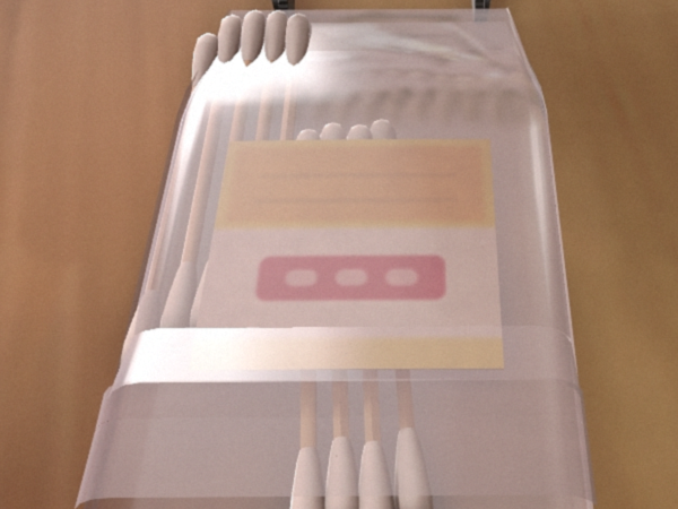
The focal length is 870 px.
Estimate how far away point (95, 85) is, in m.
0.156
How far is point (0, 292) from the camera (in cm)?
13.0
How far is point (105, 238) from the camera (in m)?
0.136
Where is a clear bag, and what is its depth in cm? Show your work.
Pixel: (295, 341)
Edge pixels: (140, 271), (564, 267)
Size in the image = √((564 - 140)² + (271 - 267)²) = 424 px
Real size ≈ 6.0 cm
Depth = focal length × real size / size in the image = 870 × 6.0 / 424 = 12.3 cm
